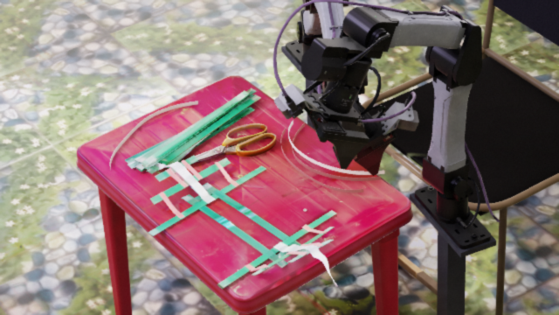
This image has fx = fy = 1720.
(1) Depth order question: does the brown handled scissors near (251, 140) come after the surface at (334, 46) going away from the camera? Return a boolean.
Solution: True
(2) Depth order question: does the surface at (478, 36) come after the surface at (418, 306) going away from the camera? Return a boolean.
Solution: False
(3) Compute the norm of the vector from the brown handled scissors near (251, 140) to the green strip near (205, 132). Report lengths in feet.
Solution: Straight line: 0.3 ft.
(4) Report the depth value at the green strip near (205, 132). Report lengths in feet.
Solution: The camera is 12.1 ft from the green strip near (205, 132).
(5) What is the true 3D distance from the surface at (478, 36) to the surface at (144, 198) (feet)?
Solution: About 2.7 ft apart.
